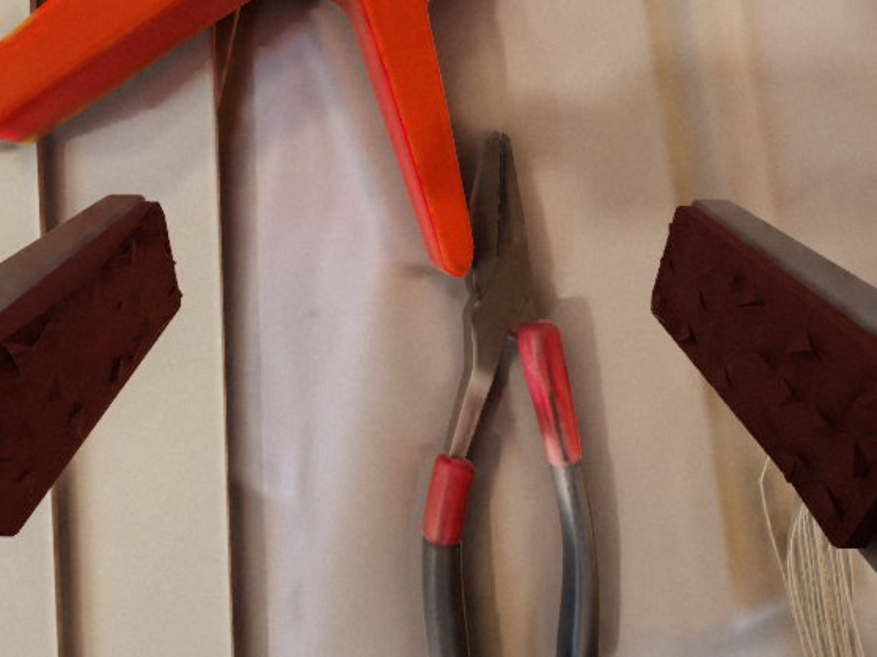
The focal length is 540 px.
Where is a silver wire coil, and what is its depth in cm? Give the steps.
Location: (816, 565)
Opposite edges: (795, 628), (854, 611)
Size in the image = sqrt((854 - 795)^2 + (628 - 611)^2) = 61 px
True size ≈ 1.8 cm
Depth = focal length * true size / size in the image = 540 * 1.8 / 61 = 15.9 cm
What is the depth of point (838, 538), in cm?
4.5
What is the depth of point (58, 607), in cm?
13.3
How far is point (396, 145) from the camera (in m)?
0.14
